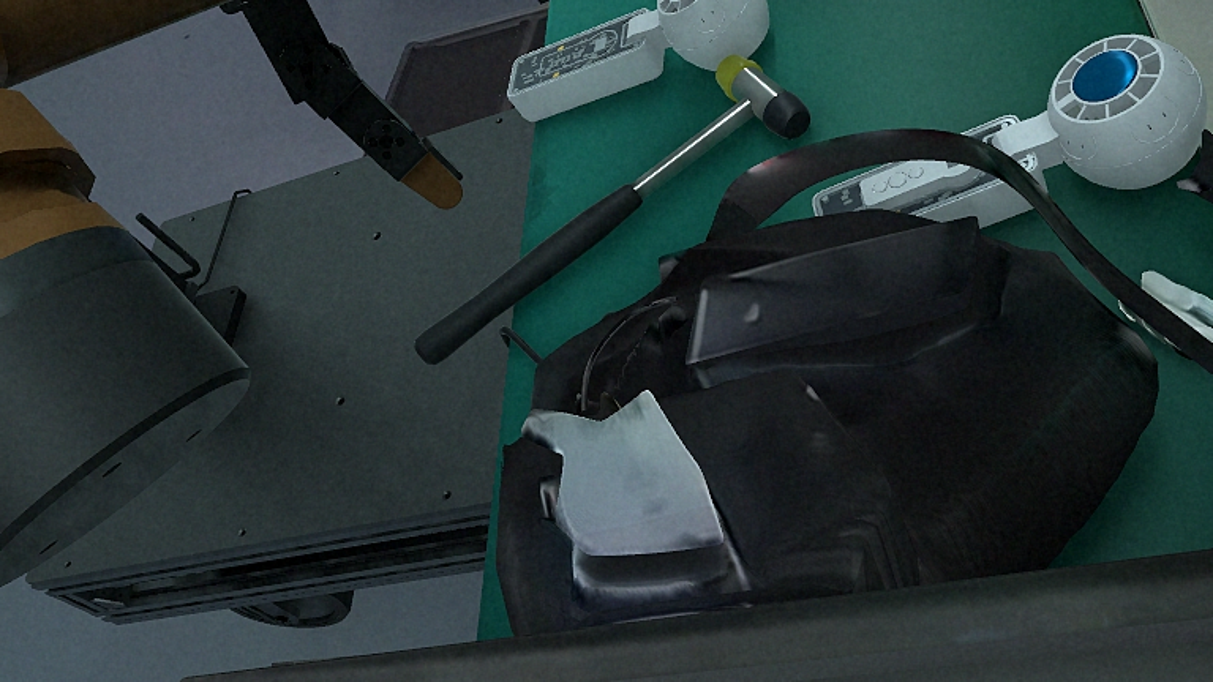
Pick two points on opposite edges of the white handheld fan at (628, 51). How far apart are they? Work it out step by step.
Actual size ≈ 17.5 cm
Edge pixels: (508, 85), (769, 12)
Apparent size = sqrt((769 - 508)^2 + (85 - 12)^2) = 271 px
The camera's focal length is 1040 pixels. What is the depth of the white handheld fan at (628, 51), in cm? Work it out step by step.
Distance = focal length * actual size / apparent size = 1040 * 17.5 / 271 = 67.2 cm
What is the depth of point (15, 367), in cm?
20.4
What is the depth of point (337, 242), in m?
1.256
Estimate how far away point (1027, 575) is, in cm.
29.4
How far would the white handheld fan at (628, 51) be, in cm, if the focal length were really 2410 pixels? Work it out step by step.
Distance = focal length * actual size / apparent size = 2410 * 17.5 / 271 = 155.6 cm
